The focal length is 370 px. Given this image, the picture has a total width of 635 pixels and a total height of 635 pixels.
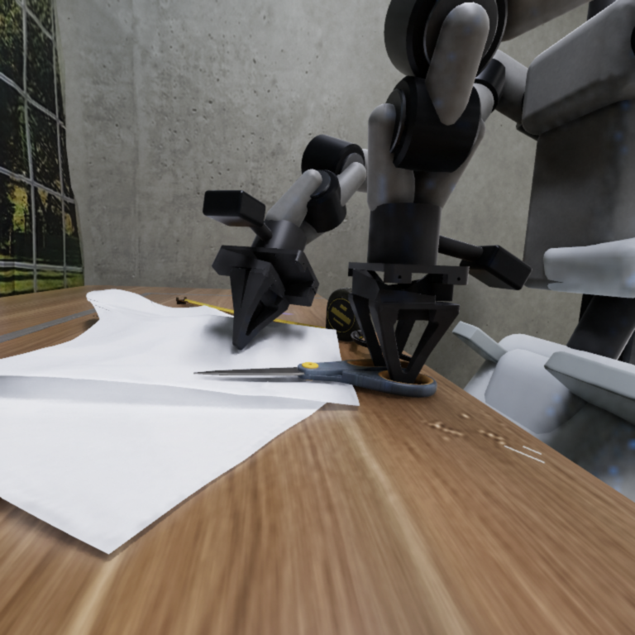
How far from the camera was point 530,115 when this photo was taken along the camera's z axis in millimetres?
648

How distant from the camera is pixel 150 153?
114.9 cm

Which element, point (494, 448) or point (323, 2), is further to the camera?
point (323, 2)

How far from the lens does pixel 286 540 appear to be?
0.135 meters

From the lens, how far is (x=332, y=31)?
1166 mm

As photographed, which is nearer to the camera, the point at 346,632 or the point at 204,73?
the point at 346,632

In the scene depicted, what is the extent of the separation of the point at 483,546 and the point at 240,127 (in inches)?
50.54

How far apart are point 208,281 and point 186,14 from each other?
2.630 feet

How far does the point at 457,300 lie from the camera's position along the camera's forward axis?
1366 mm

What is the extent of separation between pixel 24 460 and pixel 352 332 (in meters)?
0.335

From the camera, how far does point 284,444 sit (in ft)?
0.675

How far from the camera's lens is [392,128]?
0.249m

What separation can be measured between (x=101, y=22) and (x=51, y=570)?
4.777 ft

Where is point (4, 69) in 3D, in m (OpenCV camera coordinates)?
(-0.682, -0.542, 0.800)

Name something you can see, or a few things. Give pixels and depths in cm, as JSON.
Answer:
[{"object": "grey scissors", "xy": [350, 370], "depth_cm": 30.4}]

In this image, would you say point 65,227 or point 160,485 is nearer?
point 160,485

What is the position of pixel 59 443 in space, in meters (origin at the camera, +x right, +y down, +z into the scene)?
(-0.131, 0.064, 0.186)

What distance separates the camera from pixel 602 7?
568 mm
